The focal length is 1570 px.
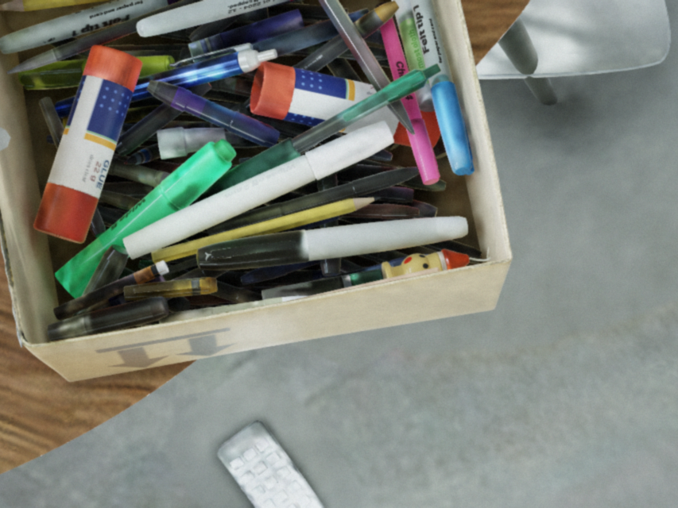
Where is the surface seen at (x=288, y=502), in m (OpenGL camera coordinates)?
(-0.041, -0.201, -1.263)

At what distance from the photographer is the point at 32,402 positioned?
2.676 ft

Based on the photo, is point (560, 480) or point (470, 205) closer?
point (470, 205)

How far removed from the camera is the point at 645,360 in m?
1.285

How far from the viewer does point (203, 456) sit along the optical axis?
1.280 metres

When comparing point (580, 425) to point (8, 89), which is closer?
point (8, 89)

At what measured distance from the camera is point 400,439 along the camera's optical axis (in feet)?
4.156

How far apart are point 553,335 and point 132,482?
0.364 meters

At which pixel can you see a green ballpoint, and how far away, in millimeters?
(339, 121), 775 millimeters

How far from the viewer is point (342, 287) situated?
0.776 meters

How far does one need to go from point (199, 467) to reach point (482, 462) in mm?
230

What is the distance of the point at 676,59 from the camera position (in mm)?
1351

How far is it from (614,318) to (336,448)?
25.3 centimetres

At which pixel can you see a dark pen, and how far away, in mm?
[261,137], 796 mm

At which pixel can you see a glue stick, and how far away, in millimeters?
(88, 123), 777 millimeters

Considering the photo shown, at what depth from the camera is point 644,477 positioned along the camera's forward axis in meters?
1.266

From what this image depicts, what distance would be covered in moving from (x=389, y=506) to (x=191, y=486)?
0.162 m

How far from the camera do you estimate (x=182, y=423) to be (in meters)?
1.282

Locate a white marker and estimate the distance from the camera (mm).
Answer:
(254, 186), 777 mm

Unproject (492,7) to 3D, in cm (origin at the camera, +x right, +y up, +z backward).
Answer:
(8.4, 13.5, -85.8)

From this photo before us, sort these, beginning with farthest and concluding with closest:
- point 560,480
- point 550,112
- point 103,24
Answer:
point 550,112 > point 560,480 > point 103,24
